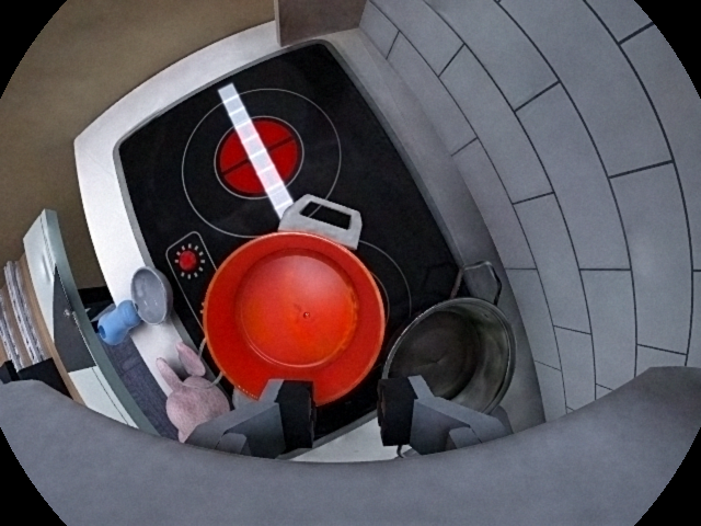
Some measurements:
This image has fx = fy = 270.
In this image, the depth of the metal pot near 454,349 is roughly 17.3 centimetres.
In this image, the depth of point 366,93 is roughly 16.4 centimetres.
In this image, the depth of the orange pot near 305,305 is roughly 15.4 centimetres.
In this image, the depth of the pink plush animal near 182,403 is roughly 12.2 centimetres.
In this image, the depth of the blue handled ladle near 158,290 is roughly 14.0 centimetres.
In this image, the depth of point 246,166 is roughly 15.2 centimetres.
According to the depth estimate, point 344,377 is 12.9 centimetres from the camera.
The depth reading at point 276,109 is 15.4 centimetres.
